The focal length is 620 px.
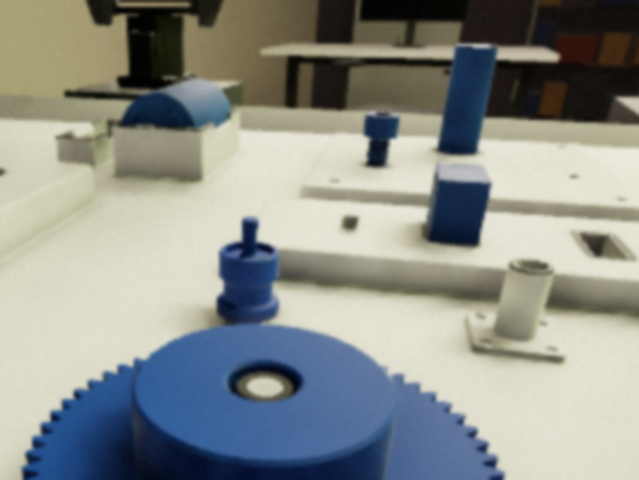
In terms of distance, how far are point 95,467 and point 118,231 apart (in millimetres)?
130

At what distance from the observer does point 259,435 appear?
0.07 m

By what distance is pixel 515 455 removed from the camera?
0.10 m

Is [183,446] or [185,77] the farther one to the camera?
[185,77]

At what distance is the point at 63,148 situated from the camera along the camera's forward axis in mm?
272

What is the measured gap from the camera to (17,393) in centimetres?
10.3

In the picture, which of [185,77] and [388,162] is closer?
[388,162]

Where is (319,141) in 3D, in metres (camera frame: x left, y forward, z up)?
(0.004, 0.354, 0.049)

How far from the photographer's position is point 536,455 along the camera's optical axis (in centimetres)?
10.1

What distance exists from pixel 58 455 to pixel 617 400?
9.8cm

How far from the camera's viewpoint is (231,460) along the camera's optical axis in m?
0.06

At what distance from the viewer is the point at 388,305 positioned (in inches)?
6.04

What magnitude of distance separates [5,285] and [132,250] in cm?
4.0

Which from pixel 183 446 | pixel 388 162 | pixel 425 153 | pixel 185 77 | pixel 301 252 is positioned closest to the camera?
pixel 183 446

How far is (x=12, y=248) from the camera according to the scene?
0.17 metres

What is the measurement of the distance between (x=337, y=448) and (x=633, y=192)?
0.20 metres

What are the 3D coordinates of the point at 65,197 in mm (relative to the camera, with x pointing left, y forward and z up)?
(84, 199, 14)
